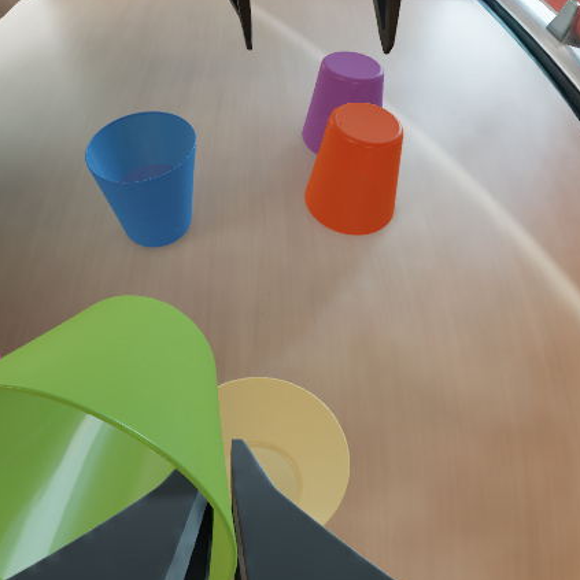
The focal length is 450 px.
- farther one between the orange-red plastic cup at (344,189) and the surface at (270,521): orange-red plastic cup at (344,189)
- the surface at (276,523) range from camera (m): 0.062
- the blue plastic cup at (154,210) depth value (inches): 11.5
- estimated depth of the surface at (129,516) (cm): 6.1
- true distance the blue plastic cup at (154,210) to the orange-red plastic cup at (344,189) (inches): 5.5
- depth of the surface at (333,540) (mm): 56
